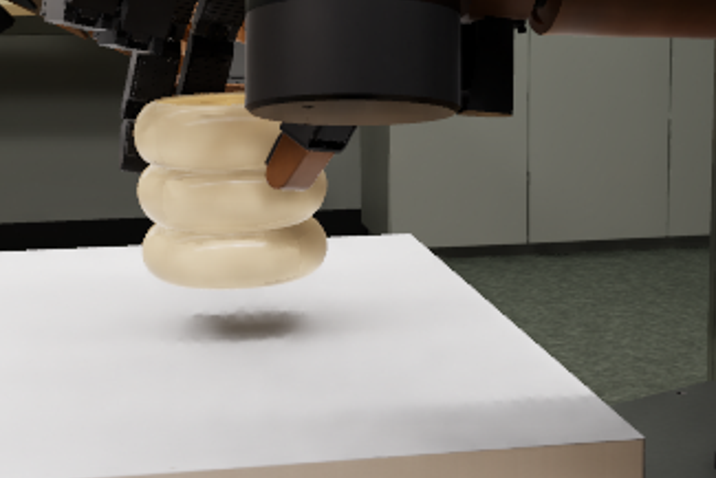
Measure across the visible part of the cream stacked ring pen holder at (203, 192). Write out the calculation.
Actual span ≈ 10.1 cm
Opposite edges: (138, 195), (325, 186)
Span in the image = √((325 - 138)² + (195 - 186)²) = 187 px
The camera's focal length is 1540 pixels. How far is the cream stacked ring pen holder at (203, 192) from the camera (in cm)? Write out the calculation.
Distance = focal length · actual span / span in the image = 1540 · 10.1 / 187 = 83.2 cm
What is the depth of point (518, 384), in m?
0.741
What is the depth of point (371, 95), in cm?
51.5
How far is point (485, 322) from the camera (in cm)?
86.4
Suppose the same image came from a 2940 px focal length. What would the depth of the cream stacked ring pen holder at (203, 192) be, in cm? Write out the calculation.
Distance = focal length · actual span / span in the image = 2940 · 10.1 / 187 = 158.8 cm
